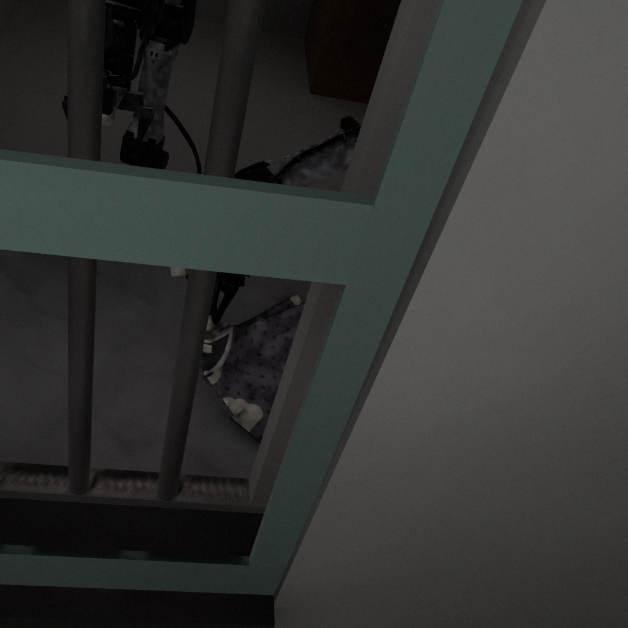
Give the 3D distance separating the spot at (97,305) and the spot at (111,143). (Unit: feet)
about 5.6 feet
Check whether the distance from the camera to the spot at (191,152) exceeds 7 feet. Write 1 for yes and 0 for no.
1
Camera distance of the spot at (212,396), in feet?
about 4.5 feet
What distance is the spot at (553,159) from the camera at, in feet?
about 1.5 feet
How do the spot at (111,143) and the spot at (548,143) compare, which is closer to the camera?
the spot at (548,143)
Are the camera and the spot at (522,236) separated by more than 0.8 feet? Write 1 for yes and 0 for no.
1
